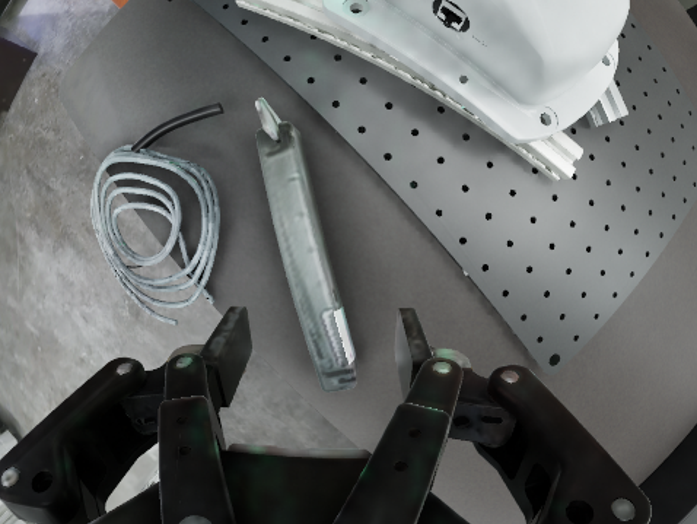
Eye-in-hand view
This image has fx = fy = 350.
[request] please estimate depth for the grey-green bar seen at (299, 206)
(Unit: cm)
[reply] 20.5 cm
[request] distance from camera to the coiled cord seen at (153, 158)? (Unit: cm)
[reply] 22.4 cm
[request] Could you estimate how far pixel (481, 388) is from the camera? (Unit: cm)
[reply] 8.8 cm
